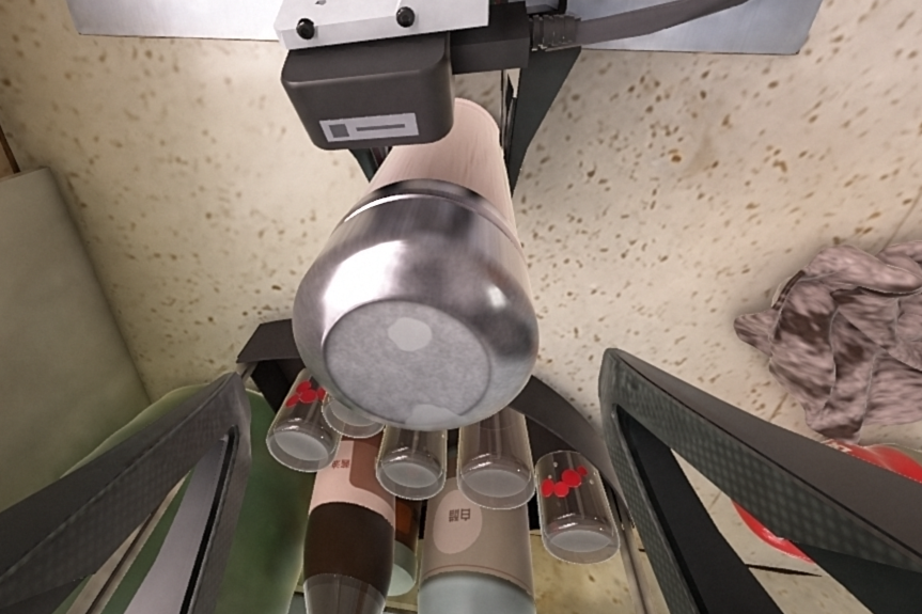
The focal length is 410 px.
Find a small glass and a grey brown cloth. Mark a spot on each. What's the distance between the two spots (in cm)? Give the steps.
Small glass: at (569, 506), depth ~ 32.0 cm
Grey brown cloth: at (838, 352), depth ~ 27.3 cm
Gap across the image ~ 20.4 cm
Depth gap = 32.0 - 27.3 = 4.7 cm
Total distance = sqrt(gap across the image**2 + depth gap**2) = sqrt(20.4**2 + 4.7**2) = 20.9 cm
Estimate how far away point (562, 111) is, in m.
0.24
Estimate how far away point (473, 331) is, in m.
0.09
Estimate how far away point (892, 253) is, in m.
0.24
